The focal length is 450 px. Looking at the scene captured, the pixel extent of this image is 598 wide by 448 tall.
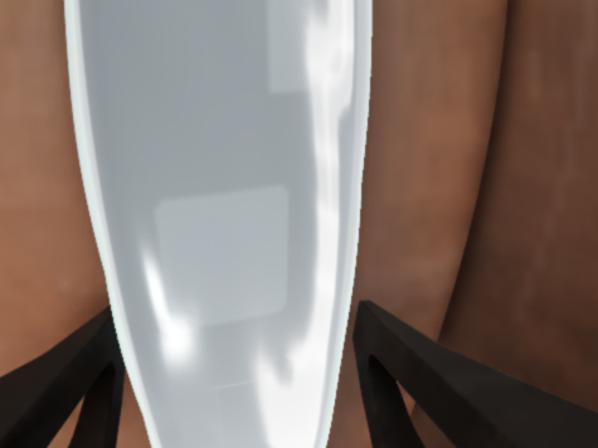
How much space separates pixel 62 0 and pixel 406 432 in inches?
4.82

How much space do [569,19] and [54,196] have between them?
0.139 m

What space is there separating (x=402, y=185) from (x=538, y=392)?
0.255 ft

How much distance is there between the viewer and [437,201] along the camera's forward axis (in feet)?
0.455

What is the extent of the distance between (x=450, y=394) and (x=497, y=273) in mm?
86

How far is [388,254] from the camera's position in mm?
141

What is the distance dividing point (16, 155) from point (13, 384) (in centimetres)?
5.2

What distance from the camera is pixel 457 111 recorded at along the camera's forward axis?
125 mm

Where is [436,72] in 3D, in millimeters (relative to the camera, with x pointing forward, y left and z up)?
(116, -39, 41)

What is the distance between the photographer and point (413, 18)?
0.106 meters

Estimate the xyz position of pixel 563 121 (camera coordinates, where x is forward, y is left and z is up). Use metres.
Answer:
(0.108, -0.074, 0.027)

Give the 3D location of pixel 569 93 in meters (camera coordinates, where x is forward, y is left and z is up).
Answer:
(0.104, -0.075, 0.034)

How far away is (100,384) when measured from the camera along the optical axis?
0.314 ft

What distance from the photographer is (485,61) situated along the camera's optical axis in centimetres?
12.1

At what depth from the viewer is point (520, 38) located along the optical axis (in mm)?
116

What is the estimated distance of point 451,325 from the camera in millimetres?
169

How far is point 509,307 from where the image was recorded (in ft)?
0.454

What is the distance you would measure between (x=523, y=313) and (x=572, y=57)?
0.080 metres
